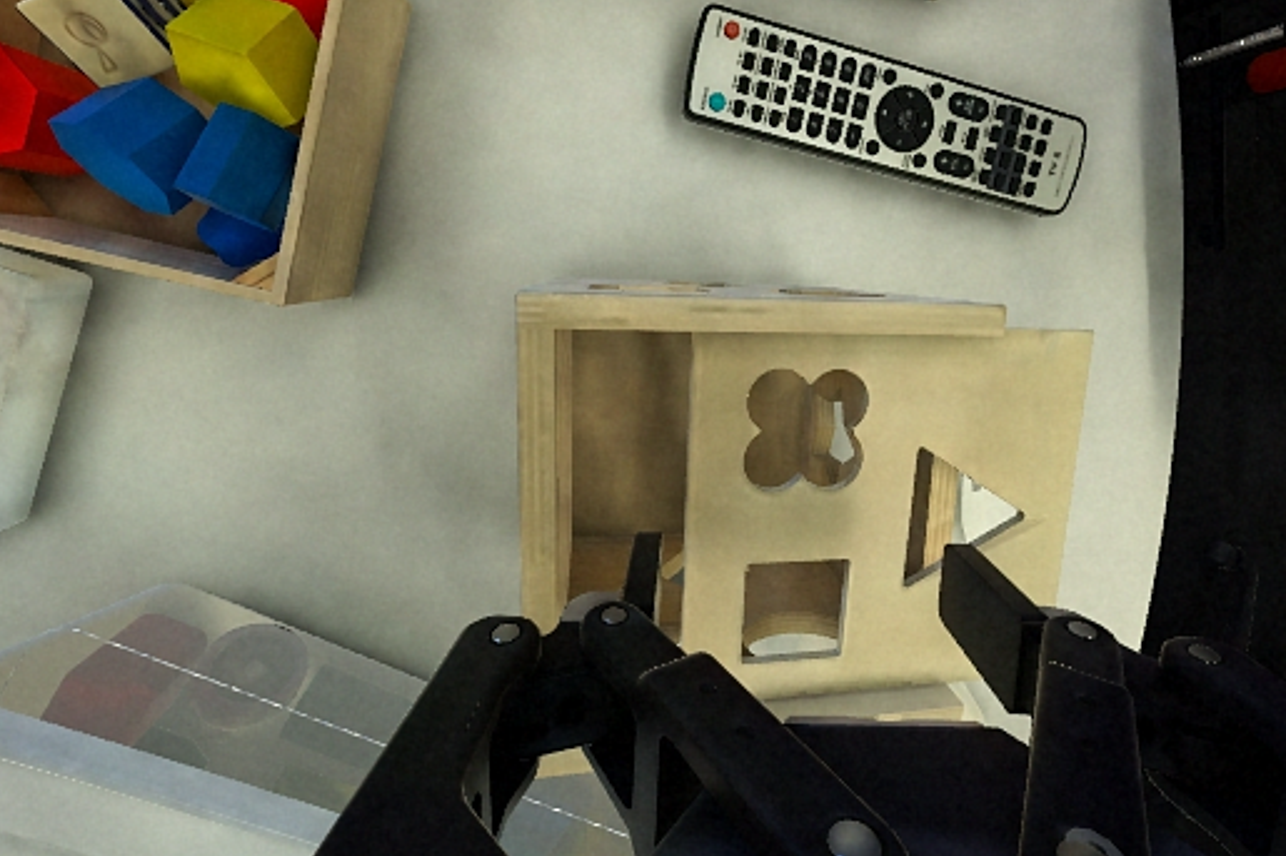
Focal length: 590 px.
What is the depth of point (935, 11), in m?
0.297
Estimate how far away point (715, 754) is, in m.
0.073
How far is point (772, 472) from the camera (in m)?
0.313
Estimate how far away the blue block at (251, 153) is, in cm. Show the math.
Physical size ~ 3.6 cm
Edge pixels: (223, 211), (268, 120)
Size in the image = sqrt((268 - 223)**2 + (211 - 120)**2) = 102 px
Distance = focal length * physical size / size in the image = 590 * 3.6 / 102 = 20.8 cm
